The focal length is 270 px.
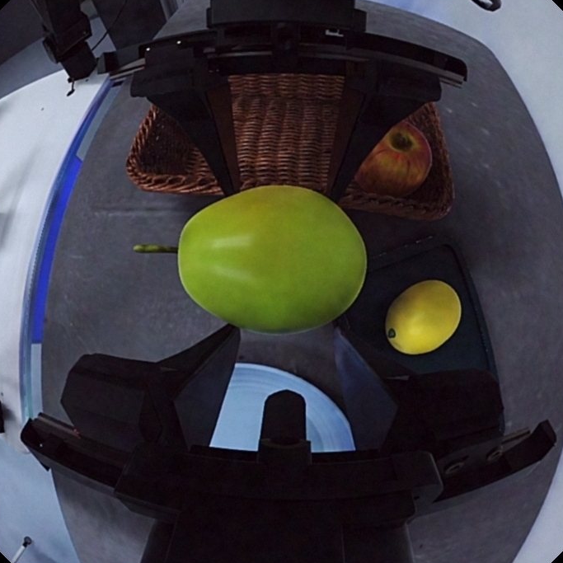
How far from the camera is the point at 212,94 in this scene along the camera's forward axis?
0.307 ft

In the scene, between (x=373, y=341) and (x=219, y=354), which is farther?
(x=373, y=341)

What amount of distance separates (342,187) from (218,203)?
6.1cm

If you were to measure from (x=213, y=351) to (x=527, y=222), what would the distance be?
426mm

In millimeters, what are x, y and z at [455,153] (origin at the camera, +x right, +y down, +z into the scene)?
(230, -169, 276)

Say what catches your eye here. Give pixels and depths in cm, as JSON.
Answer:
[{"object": "green fruit", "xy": [241, 269], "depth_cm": 9.4}, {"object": "yellow lemon", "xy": [407, 319], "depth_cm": 18.5}]

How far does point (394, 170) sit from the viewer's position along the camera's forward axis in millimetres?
187

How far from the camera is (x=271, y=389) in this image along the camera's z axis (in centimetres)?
22.2

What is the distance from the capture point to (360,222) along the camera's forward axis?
0.255 meters

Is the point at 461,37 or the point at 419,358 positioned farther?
the point at 461,37

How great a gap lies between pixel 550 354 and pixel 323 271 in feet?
1.300

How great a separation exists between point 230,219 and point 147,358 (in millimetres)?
197

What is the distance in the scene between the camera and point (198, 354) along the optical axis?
9.4cm

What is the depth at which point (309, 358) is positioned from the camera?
23.2 centimetres

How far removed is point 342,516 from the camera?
2.8cm

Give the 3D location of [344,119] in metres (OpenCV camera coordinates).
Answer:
(0.031, -0.080, 0.113)

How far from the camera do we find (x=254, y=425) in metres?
0.217

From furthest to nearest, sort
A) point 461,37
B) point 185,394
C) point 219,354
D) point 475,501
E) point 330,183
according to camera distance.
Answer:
point 461,37 → point 475,501 → point 330,183 → point 219,354 → point 185,394
